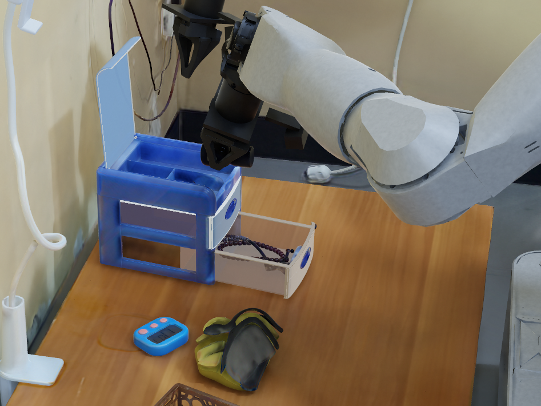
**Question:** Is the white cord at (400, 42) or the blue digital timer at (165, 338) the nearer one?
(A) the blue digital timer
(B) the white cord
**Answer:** (A) the blue digital timer

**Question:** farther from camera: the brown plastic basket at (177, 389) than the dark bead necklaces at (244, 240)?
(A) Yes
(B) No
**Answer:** (B) No

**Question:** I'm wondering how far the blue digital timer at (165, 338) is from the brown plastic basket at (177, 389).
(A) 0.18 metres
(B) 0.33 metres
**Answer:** (A) 0.18 metres

